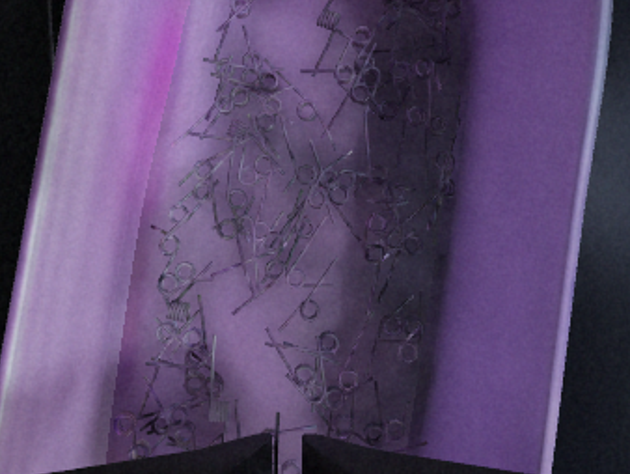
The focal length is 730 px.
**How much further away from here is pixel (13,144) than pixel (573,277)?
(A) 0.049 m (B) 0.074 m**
A

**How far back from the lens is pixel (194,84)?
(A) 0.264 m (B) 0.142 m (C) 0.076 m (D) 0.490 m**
B

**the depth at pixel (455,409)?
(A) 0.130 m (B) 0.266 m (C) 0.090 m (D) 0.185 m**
A

